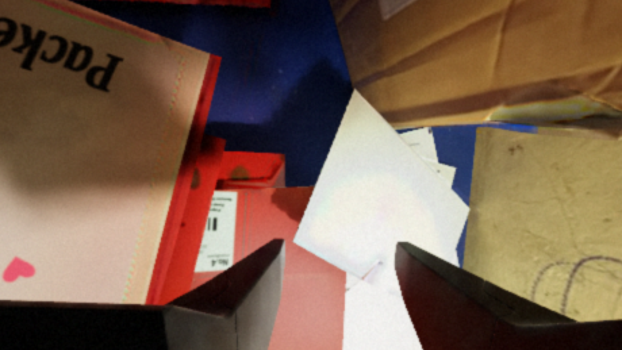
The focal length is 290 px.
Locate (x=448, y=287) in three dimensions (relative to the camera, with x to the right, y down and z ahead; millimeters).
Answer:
(34, 28, 71)

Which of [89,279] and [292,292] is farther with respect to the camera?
[292,292]

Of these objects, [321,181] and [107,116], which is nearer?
[107,116]

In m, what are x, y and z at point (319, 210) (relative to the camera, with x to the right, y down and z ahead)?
(0.005, 0.020, 0.160)

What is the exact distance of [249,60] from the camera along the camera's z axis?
0.217m

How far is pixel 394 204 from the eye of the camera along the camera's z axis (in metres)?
0.203

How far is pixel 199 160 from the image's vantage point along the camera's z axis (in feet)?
0.507

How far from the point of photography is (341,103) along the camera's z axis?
247 millimetres

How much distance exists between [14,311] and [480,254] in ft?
1.147

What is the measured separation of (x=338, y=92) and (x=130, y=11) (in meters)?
0.157

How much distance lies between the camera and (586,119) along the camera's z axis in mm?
119

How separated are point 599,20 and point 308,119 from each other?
170mm

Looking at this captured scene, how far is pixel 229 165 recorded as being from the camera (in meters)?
0.178

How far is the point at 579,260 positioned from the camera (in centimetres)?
22.4

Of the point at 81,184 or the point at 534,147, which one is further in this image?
the point at 534,147

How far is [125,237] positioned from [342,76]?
0.645 ft

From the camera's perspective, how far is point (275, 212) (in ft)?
0.581

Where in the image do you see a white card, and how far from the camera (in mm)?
(357, 187), 181 mm
